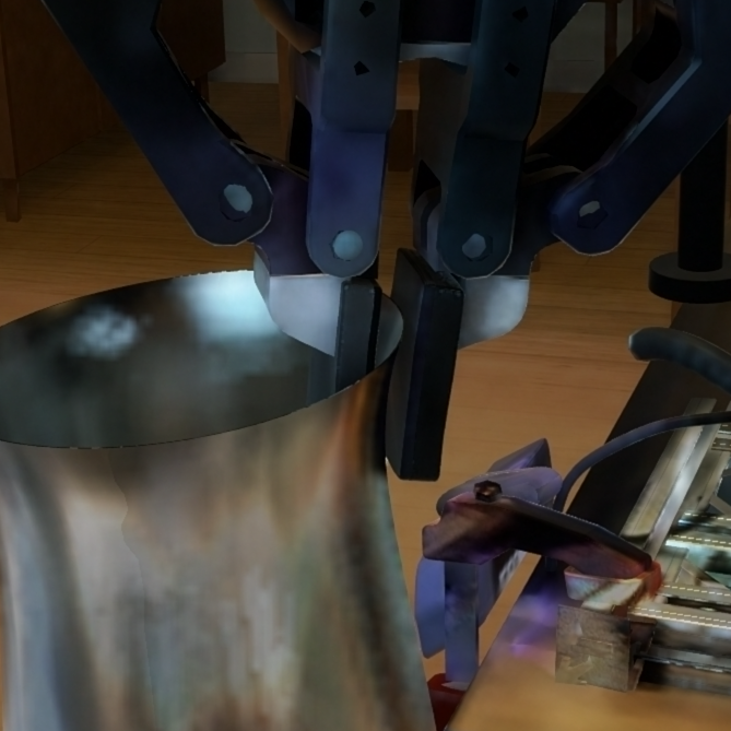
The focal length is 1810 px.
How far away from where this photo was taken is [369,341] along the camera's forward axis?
301 millimetres

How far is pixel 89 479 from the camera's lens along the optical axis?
0.275 metres

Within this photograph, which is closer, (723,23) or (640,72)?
(723,23)

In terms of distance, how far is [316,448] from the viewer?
0.284 meters

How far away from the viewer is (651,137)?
0.296m

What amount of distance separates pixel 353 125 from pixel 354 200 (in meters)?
0.013

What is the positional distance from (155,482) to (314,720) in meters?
0.052

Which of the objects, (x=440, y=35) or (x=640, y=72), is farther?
(x=640, y=72)

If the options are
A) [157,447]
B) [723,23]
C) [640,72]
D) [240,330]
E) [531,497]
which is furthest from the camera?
[531,497]

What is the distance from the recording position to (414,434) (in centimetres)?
30.9

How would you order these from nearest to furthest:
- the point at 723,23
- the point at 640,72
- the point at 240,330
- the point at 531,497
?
the point at 723,23, the point at 640,72, the point at 240,330, the point at 531,497

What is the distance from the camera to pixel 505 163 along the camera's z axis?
292 millimetres

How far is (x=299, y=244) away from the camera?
0.296 m

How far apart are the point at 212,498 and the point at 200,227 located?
4.3cm

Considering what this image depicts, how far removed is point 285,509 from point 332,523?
1.1cm

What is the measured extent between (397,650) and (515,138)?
3.56 inches

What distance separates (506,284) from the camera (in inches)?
12.04

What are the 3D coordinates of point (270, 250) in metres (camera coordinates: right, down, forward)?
(-0.016, -0.019, 0.296)

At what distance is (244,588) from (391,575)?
0.035m

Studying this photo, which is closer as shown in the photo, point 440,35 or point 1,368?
point 440,35

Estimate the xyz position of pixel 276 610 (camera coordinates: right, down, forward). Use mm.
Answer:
(-14, 39, 290)

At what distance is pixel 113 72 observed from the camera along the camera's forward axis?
27.4cm

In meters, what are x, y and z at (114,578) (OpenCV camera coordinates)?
(-0.040, 0.034, 0.285)
